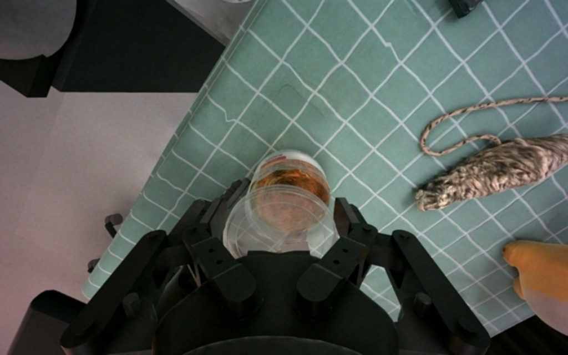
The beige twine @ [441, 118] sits 22.3 cm from the camera.
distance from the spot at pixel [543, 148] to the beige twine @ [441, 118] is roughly 9.2 cm
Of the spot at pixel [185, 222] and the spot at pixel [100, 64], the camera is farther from the spot at pixel [100, 64].
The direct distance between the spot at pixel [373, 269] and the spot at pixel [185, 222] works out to 26.8 cm.
